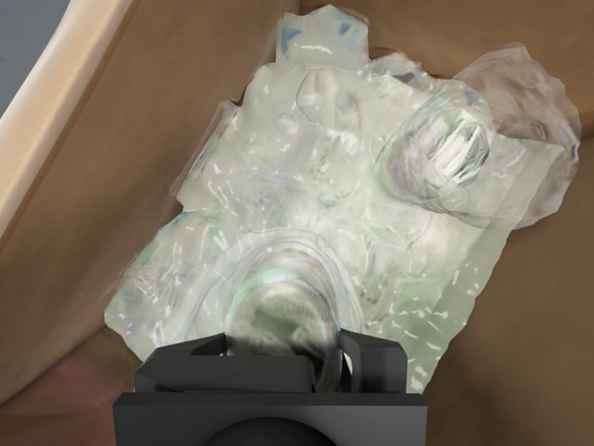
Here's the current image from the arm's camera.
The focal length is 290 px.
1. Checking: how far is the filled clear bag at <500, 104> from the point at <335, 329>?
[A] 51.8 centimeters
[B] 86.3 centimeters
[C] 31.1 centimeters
[C] 31.1 centimeters
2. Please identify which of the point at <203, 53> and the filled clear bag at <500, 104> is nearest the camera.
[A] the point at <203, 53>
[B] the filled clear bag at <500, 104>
[A] the point at <203, 53>
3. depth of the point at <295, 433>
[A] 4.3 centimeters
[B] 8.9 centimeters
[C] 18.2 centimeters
[B] 8.9 centimeters
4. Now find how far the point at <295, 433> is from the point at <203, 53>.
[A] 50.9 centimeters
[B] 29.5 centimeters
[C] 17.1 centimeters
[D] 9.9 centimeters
[B] 29.5 centimeters
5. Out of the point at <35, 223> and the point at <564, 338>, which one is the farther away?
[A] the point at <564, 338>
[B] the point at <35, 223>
[A] the point at <564, 338>
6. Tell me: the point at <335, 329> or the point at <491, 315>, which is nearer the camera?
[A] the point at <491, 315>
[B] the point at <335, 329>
[B] the point at <335, 329>
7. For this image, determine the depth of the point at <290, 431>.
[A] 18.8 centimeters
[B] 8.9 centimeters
[B] 8.9 centimeters
